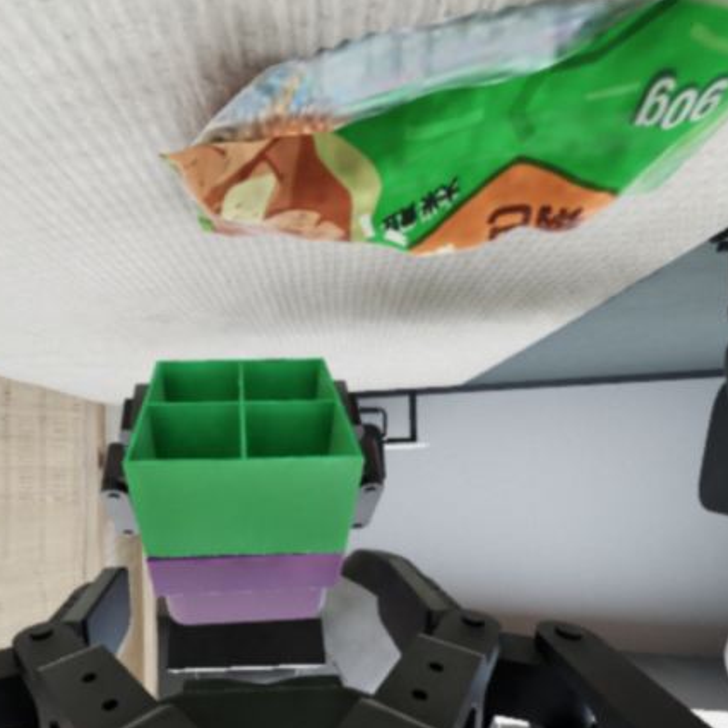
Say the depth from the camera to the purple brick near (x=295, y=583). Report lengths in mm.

~125 millimeters

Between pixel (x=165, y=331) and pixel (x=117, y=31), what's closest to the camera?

pixel (x=117, y=31)

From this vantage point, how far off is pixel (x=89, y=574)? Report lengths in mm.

~689 millimeters

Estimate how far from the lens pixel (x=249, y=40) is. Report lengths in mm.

~159 millimeters

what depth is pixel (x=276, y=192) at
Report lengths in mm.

~167 millimeters

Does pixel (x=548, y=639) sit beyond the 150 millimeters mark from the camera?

nope

